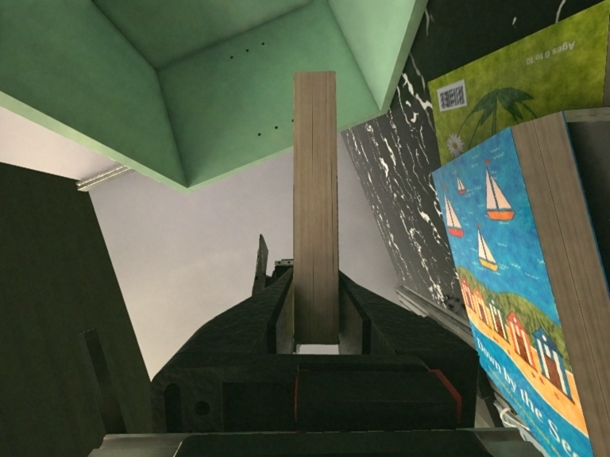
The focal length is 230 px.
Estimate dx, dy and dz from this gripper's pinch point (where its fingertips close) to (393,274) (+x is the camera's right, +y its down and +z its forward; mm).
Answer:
(293, 119, 642)

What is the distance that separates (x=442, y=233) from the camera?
1.102 ft

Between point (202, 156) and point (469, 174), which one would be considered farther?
point (202, 156)

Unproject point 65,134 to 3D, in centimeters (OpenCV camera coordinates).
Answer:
(-21.6, -8.5, 20.7)

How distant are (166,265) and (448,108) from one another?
0.923 meters

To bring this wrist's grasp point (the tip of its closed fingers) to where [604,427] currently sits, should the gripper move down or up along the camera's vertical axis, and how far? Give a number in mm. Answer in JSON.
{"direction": "down", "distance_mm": 52}

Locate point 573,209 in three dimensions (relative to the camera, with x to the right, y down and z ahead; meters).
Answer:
(0.118, -0.008, 0.101)

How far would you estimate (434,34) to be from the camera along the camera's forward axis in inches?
8.49

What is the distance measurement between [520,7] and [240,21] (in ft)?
1.309

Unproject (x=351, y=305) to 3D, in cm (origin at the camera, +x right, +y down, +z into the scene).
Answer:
(1.7, 2.9, 8.6)

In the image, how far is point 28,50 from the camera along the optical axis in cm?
19.0

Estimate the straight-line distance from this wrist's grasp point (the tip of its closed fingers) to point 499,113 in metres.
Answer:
0.174

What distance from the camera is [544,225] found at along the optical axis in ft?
0.341

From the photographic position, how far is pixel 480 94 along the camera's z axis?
0.167 m

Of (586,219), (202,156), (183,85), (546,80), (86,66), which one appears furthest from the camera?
(183,85)

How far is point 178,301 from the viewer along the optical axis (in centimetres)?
82.6

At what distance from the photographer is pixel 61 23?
0.236 metres

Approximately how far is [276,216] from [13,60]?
651mm

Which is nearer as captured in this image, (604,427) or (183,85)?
(604,427)

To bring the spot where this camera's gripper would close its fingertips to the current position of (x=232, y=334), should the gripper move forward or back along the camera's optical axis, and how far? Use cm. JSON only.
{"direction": "back", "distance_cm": 7.2}

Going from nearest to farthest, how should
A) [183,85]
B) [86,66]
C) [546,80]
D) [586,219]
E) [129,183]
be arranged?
1. [586,219]
2. [546,80]
3. [86,66]
4. [183,85]
5. [129,183]

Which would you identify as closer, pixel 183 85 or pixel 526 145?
pixel 526 145

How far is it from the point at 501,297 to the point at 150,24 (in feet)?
1.780

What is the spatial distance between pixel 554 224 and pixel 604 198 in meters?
0.027

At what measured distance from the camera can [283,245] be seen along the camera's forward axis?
2.639 ft

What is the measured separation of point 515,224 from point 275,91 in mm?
372

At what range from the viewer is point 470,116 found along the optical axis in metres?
0.182
